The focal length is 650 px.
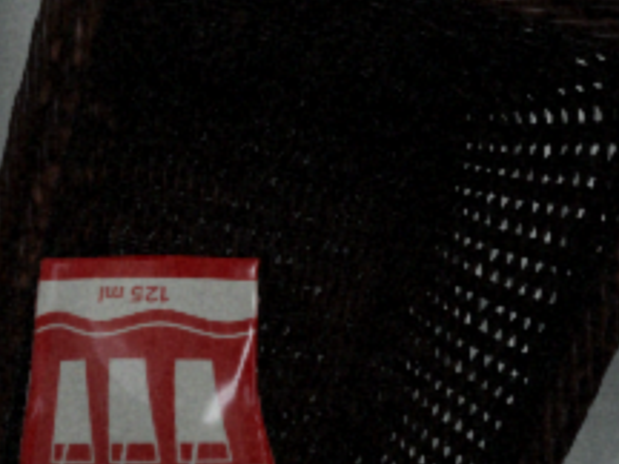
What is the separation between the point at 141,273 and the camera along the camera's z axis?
0.13m

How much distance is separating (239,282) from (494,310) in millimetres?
147

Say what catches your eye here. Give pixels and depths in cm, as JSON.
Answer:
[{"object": "dark brown woven basket", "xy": [368, 7], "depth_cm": 20.1}]

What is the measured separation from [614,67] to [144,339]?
0.16 m

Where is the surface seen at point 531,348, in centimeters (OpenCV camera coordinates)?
(7.0, 3.9, 24.0)

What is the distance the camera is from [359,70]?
0.25m

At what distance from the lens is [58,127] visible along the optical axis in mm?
152

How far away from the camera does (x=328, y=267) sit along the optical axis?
0.955 ft

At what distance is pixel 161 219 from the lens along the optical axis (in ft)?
0.86

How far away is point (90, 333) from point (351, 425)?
0.20 m

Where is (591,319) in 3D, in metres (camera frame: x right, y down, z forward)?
(0.081, 0.027, 0.222)

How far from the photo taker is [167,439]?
11.8 centimetres

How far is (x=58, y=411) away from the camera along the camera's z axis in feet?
0.39

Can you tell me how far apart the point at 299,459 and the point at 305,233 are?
11.2 centimetres

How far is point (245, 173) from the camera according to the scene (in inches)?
10.65
